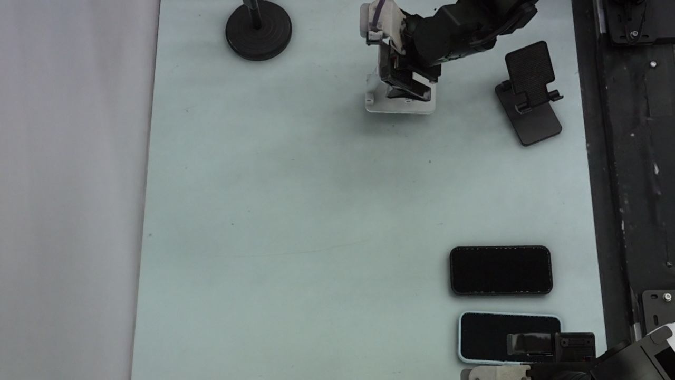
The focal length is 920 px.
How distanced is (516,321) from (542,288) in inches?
2.54

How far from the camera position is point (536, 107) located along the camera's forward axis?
1.483 meters

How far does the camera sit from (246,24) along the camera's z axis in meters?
1.555

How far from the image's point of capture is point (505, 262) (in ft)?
4.569

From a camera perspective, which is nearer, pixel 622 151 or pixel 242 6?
pixel 622 151

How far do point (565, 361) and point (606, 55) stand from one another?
677mm

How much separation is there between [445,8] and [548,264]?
442 millimetres

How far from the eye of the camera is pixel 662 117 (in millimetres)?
1475

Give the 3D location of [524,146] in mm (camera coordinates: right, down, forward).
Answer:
(297, -69, 1469)

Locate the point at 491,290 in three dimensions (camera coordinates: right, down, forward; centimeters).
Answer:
(22.9, 14.9, 137.9)

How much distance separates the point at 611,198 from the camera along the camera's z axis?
4.761 ft

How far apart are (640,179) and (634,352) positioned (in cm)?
66.3

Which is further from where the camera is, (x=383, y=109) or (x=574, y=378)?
(x=383, y=109)

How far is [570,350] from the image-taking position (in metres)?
1.020

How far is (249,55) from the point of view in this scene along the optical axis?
1545mm

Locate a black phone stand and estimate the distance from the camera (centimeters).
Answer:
(534,65), 140.2 centimeters

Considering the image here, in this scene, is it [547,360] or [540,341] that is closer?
[540,341]

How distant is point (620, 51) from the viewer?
4.986 ft
